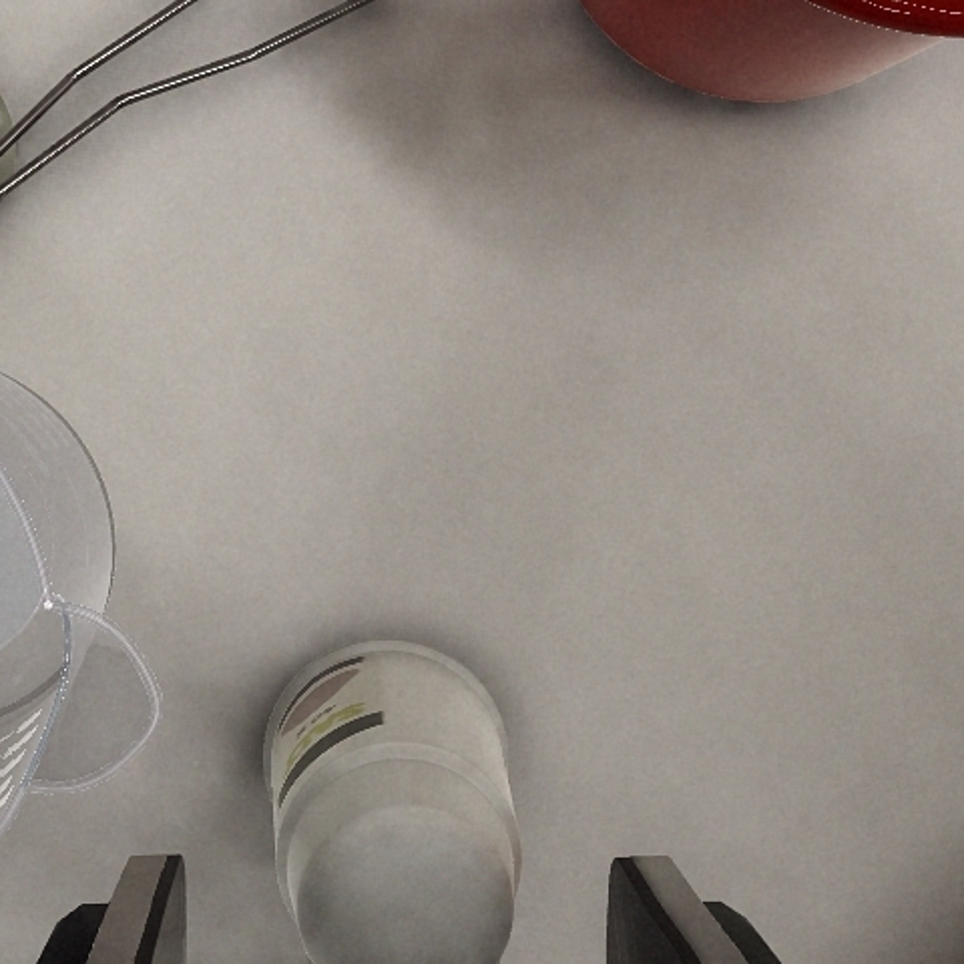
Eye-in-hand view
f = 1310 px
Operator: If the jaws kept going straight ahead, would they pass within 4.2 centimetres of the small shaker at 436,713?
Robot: Yes.
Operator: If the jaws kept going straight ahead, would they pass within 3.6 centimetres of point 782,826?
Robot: No.
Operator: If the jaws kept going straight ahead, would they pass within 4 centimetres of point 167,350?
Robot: No.
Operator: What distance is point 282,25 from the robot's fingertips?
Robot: 14.9 centimetres.
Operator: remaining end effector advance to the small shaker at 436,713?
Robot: 3.7 centimetres.
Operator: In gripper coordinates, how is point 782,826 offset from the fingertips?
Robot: 7.5 centimetres to the right, 1.5 centimetres down, 7.2 centimetres forward.
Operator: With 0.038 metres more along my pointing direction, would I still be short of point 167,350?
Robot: Yes.
